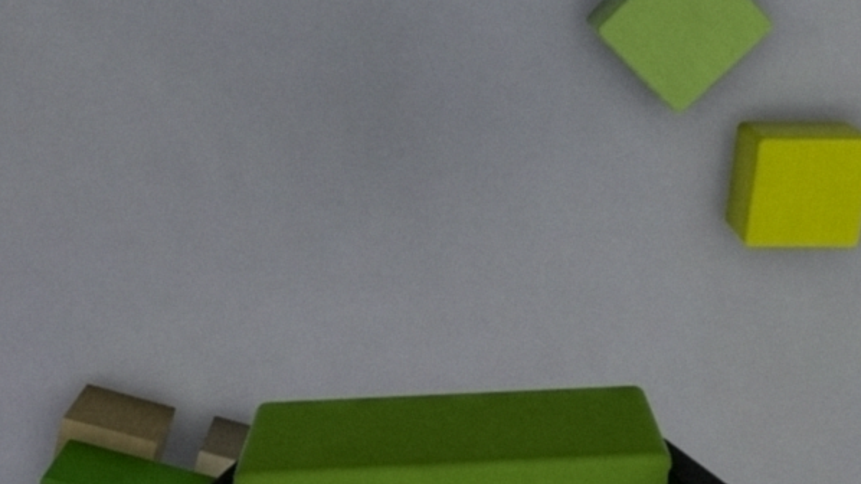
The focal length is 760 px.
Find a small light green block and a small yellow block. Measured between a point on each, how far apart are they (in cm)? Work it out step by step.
Small light green block: at (667, 36), depth ≈ 16.6 cm
Small yellow block: at (827, 202), depth ≈ 18.1 cm
Offset across the image ≈ 5.6 cm
Depth offset = 18.1 - 16.6 = 1.5 cm
Distance = sqrt(offset across the image^2 + depth offset^2) = sqrt(5.6^2 + 1.5^2) = 5.8 cm
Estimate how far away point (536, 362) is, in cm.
21.2
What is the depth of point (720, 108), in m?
0.189
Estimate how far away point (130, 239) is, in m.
0.198
